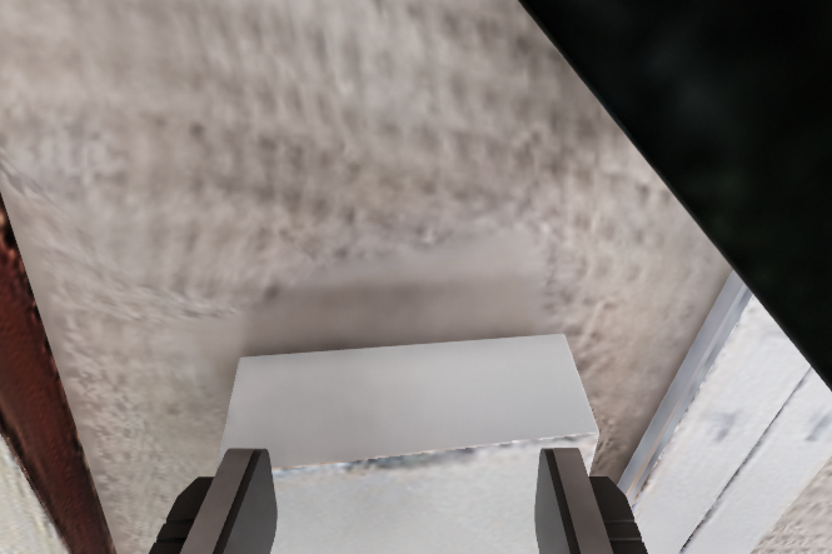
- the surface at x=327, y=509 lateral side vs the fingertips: Left
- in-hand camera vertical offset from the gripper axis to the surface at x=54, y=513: Down by 0.05m
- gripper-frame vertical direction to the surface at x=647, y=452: Down
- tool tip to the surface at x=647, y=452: 0.12m
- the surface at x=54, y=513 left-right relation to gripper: Left
